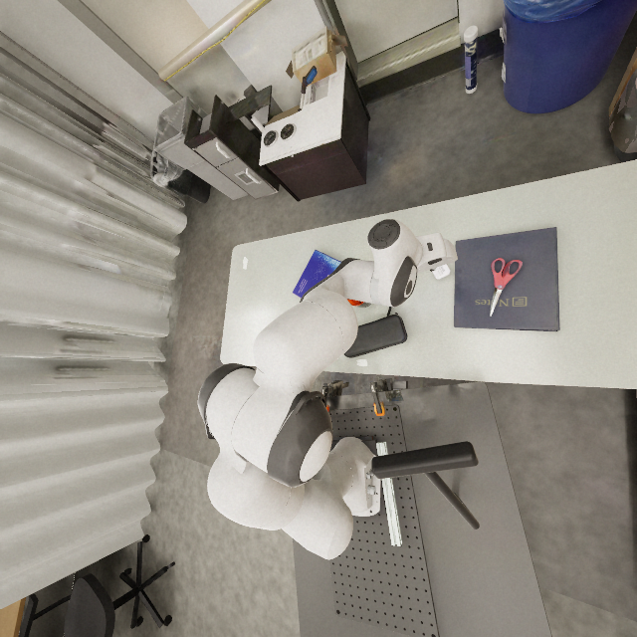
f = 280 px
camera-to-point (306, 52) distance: 64 inches
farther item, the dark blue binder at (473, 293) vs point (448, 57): point (448, 57)
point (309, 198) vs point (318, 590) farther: point (309, 198)
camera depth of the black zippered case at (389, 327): 37 inches
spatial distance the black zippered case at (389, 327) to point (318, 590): 35 inches
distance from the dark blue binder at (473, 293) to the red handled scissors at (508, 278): 4 inches
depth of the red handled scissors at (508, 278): 33 inches
